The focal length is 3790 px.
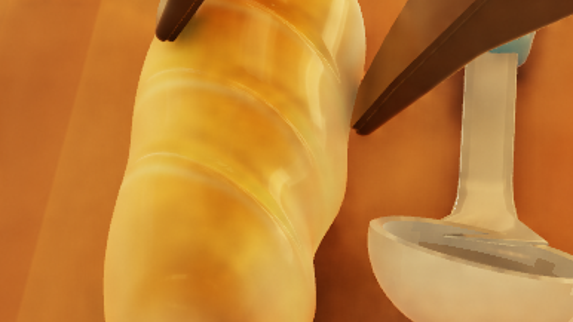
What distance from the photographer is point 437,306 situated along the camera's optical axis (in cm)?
55.5

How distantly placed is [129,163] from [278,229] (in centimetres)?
3.1

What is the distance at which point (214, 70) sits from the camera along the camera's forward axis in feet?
1.874

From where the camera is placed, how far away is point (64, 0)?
63.2cm

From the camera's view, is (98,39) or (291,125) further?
(98,39)

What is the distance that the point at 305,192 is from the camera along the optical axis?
56.2 centimetres

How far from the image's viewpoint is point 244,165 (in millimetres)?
553

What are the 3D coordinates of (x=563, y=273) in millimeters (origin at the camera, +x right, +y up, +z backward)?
(42, -17, -575)

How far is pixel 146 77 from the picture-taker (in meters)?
0.583

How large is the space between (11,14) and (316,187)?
8.5cm

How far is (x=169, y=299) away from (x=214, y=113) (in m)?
0.039

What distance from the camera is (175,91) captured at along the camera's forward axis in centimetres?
56.9

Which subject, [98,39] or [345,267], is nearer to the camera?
[345,267]

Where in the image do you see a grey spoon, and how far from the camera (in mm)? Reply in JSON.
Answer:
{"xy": [518, 300], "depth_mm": 552}

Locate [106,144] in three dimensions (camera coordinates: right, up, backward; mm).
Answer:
(-29, 3, -604)

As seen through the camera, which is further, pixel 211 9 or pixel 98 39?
pixel 98 39

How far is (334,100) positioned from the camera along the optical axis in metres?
0.579
